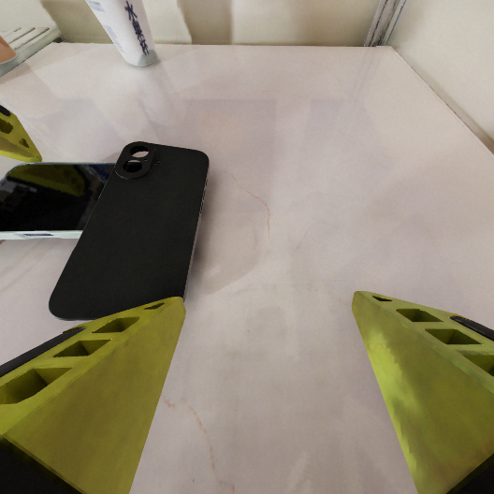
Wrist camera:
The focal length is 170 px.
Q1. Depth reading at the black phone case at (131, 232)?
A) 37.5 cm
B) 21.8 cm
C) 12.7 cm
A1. C

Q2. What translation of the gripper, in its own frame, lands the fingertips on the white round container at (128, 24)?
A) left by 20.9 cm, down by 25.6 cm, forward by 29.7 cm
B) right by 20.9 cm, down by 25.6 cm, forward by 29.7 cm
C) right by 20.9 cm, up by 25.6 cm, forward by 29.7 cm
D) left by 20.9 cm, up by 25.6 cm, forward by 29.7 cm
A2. D

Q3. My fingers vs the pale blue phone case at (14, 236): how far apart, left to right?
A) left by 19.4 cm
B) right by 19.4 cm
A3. A

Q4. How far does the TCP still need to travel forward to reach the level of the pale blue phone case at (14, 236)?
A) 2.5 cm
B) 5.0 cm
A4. B

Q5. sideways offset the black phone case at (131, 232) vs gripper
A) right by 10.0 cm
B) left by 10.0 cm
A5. B

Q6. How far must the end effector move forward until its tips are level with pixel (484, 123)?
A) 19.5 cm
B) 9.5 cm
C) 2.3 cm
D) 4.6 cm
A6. A

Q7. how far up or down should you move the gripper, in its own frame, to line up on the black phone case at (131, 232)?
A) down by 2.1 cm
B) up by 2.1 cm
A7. B

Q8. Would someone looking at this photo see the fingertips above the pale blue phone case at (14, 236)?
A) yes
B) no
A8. B

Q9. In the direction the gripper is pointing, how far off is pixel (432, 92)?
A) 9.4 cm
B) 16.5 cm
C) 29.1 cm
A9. C

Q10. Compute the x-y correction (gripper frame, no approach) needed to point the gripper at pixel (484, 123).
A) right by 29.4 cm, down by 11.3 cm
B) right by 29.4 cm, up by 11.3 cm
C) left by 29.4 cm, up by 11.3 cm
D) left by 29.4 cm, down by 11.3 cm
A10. B

